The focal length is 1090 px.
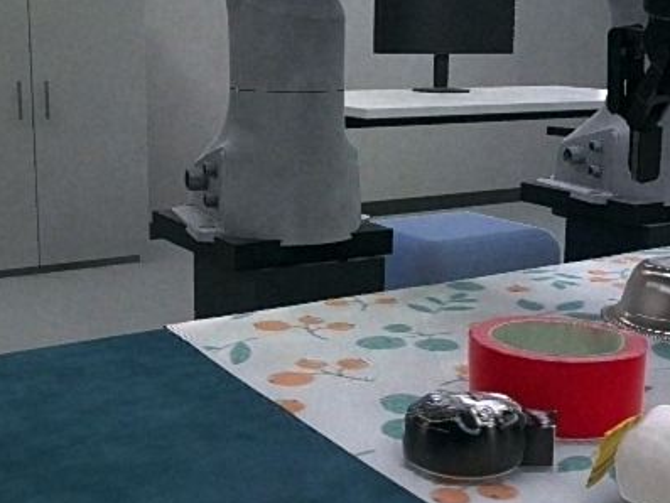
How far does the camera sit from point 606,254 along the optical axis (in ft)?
4.257

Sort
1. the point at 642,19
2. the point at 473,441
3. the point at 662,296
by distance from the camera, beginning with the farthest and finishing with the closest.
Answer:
the point at 642,19 > the point at 662,296 > the point at 473,441

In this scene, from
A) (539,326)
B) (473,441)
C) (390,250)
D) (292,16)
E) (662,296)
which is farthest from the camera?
(390,250)

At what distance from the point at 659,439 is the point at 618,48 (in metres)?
0.341

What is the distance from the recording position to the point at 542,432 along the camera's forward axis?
0.541 metres

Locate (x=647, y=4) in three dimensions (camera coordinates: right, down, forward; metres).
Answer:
(0.195, -0.155, 0.673)

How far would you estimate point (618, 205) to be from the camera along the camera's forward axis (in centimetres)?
125.2

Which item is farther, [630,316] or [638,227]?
[638,227]

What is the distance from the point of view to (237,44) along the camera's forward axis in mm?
1007

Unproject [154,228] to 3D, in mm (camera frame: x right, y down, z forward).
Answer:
(-190, -24, 1152)

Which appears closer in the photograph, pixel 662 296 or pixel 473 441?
pixel 473 441

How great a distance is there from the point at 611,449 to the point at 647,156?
295 millimetres

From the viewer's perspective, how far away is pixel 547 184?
4.502 ft

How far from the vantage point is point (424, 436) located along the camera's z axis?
53.4 cm

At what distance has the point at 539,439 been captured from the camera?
1.777 ft

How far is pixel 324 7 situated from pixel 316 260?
0.234 meters

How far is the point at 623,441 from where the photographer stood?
1.595ft

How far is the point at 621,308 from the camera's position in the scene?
826 mm

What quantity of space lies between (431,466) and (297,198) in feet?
1.653

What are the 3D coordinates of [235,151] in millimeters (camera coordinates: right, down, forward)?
(-92, -93, 1012)

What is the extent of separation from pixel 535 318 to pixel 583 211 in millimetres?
666

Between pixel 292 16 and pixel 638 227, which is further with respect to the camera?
pixel 638 227

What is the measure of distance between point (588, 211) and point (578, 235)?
0.163 feet
